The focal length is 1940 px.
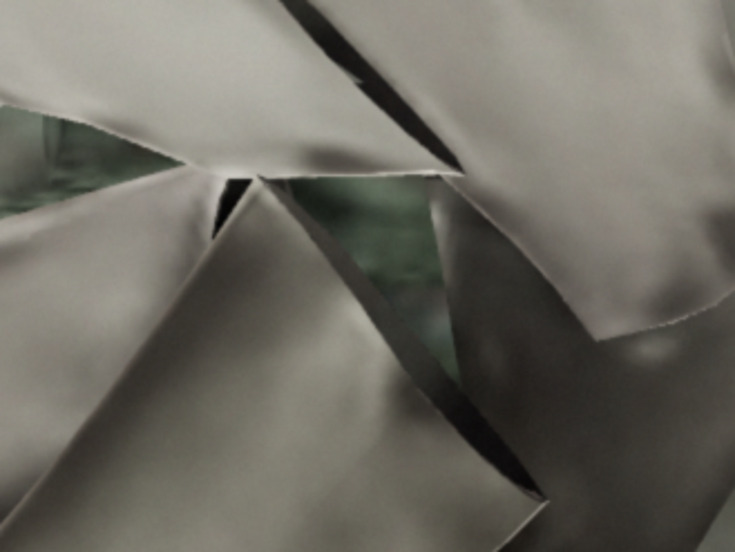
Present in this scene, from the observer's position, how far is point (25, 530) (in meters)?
0.19

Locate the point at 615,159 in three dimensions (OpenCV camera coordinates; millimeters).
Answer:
(24, -11, 186)

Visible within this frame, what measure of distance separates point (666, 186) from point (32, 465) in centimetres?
7.0

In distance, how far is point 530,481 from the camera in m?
0.20

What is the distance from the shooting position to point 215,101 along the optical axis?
0.19 meters

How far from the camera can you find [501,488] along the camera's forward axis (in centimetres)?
19.4

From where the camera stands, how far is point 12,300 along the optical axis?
0.20m

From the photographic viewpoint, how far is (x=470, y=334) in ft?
0.69

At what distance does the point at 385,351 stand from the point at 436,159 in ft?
0.06

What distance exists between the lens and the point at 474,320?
8.30 inches

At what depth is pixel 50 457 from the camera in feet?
0.65

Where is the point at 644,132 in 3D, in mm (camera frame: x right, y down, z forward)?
(25, -13, 180)

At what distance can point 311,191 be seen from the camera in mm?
237

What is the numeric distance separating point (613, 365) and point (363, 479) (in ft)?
0.11

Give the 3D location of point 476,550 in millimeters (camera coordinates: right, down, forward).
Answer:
(11, 27, 195)

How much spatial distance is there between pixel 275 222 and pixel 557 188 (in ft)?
0.09
